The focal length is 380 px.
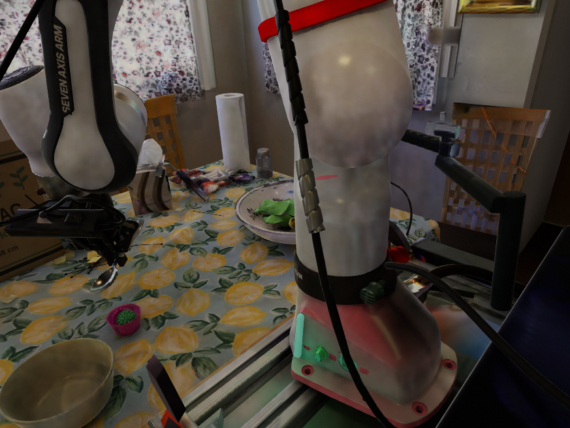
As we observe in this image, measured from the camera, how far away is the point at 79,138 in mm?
444

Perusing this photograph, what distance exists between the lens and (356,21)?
276 mm

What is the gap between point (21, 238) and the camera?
89.4 centimetres

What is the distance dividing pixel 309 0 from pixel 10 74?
17.16 inches

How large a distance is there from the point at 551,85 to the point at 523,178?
515mm

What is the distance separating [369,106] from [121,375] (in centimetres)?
59.2

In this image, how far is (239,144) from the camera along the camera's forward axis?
1.393m

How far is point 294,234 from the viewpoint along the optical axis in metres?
0.876

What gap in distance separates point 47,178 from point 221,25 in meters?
1.795

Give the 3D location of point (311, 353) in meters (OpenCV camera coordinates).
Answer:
(0.033, 0.175, 0.476)

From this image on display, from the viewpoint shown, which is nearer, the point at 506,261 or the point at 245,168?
the point at 506,261

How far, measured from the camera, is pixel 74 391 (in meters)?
0.594

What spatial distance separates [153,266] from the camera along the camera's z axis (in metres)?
0.908

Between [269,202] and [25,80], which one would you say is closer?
[25,80]

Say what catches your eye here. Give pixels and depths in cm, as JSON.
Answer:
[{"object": "paper towel roll", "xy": [232, 133], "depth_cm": 136.9}, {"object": "beige bowl", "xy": [28, 393], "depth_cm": 57.0}, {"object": "silver spoon", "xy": [103, 278], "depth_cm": 71.0}, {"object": "chair", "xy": [532, 121], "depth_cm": 130.0}]

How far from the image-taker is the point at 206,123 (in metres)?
2.183

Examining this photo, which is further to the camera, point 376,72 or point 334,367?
point 334,367

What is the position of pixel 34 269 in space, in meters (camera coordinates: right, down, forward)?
(-0.593, 0.132, 0.924)
